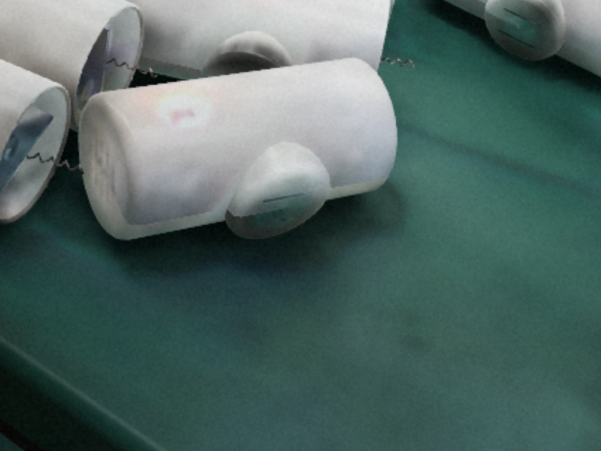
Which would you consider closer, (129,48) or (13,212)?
(13,212)

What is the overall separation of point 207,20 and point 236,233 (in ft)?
0.27

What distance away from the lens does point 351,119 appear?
1.254 feet

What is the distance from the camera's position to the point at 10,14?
37.8 centimetres

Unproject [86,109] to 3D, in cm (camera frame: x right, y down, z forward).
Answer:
(-6.4, -3.5, 36.9)

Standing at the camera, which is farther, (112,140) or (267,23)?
(267,23)

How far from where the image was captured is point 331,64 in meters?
0.40

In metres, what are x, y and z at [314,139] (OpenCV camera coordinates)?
(0.004, -0.027, 0.376)

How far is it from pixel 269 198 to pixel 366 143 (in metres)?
0.04

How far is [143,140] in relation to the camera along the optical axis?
35.0 centimetres

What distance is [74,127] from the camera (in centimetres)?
39.0

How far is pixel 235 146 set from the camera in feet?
1.19

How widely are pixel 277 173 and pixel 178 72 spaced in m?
0.08

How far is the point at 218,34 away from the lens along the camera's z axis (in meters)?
0.42

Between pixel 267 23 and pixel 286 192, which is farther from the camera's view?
pixel 267 23

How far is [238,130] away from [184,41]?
0.07 metres

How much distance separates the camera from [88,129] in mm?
371
